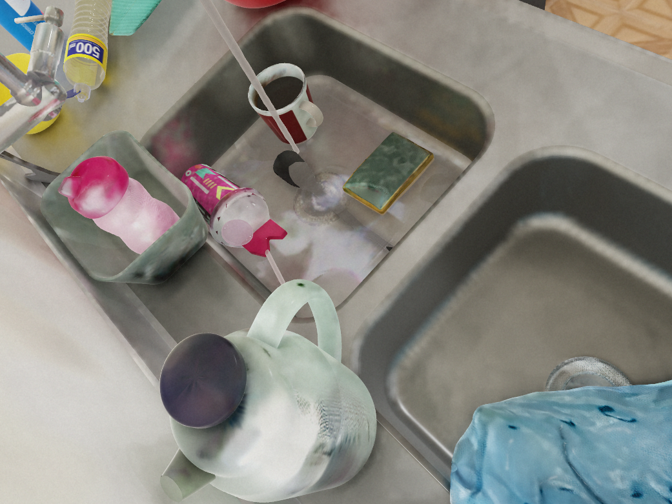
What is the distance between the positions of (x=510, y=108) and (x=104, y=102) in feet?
1.888

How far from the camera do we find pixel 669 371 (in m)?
0.551

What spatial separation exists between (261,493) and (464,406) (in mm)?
345

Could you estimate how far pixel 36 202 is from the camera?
0.635m

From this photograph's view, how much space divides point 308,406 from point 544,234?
44.7 cm

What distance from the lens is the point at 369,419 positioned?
1.418 ft

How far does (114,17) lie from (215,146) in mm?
255

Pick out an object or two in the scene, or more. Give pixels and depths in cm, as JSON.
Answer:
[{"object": "steel sink basin", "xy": [410, 91], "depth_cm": 67.7}]

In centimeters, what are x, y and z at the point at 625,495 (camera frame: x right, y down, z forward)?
(23.8, 20.1, 43.0)

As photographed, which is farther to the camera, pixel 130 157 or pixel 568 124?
pixel 130 157

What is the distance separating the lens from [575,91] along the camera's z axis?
0.552 metres

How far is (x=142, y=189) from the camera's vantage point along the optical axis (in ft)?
1.738

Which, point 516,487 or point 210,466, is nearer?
point 210,466

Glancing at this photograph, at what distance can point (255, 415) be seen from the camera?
27.8 cm

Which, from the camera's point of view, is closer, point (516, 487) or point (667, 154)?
point (516, 487)

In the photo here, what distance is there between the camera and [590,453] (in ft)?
1.502

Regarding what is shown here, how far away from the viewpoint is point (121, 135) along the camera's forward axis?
61.5 centimetres

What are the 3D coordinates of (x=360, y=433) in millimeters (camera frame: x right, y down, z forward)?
(19, 140, 395)
